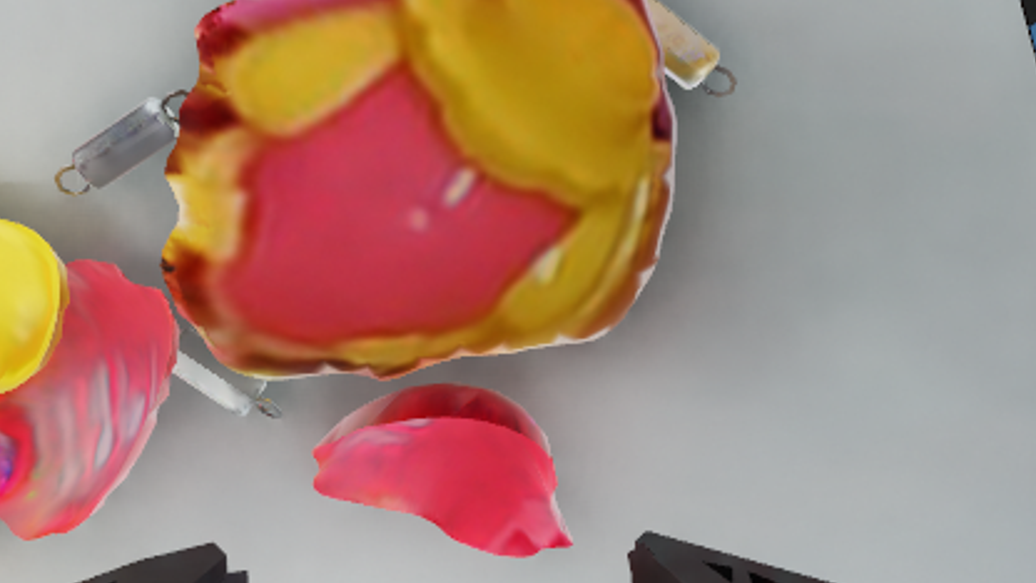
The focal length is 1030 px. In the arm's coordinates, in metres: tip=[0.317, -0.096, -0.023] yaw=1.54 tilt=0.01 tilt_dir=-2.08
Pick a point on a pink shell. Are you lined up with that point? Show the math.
Pink shell: pixel (434, 472)
Going straight down, the gripper lands at: (436, 439)
Offset right in the picture ~ 0.000 m
Offset up in the picture ~ -0.006 m
Picture right, in the arm's axes = (cos(yaw), sin(yaw)) = (cos(1.54), sin(1.54)) = (0.031, 1.000)
Picture up, in the arm's axes = (-sin(yaw), cos(yaw)) = (-1.000, 0.031)
Move = offset right * picture right + offset up * picture up = 0.000 * (0.031, 1.000) + (-0.006) * (-1.000, 0.031) = (0.006, 0.000) m
New position = tip + move = (0.317, -0.096) + (0.006, 0.000) = (0.323, -0.096) m
Length of the move = sqrt(0.006**2 + 0.000**2) = 0.006 m
Lined up (within 0.02 m)? 0.006 < 0.02, so yes
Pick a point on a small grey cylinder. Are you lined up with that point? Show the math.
Small grey cylinder: pixel (133, 145)
Going straight down, the gripper lands at: (436, 439)
Offset right in the picture ~ -0.044 m
Offset up in the picture ~ 0.049 m
Picture right, in the arm's axes = (cos(yaw), sin(yaw)) = (cos(1.54), sin(1.54)) = (0.031, 1.000)
Picture up, in the arm's axes = (-sin(yaw), cos(yaw)) = (-1.000, 0.031)
Move = offset right * picture right + offset up * picture up = -0.044 * (0.031, 1.000) + 0.049 * (-1.000, 0.031) = (-0.050, -0.042) m
New position = tip + move = (0.317, -0.096) + (-0.050, -0.042) = (0.267, -0.138) m
Length of the move = sqrt((-0.050)**2 + (-0.042)**2) = 0.065 m
Lined up (within 0.02 m)? 0.065 >= 0.02, so no
